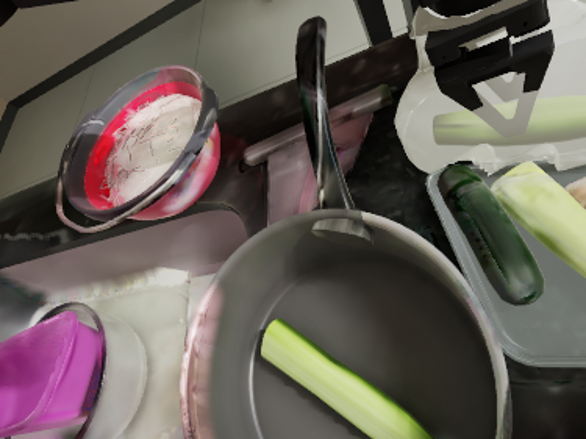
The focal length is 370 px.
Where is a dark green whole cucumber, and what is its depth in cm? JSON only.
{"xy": [505, 239], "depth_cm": 25.8}
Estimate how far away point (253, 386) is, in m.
0.33
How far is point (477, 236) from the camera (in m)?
0.27
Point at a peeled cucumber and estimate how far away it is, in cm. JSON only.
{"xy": [553, 217], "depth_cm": 25.8}
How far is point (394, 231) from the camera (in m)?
0.24
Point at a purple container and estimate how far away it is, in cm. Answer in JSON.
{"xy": [49, 386], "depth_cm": 44.6}
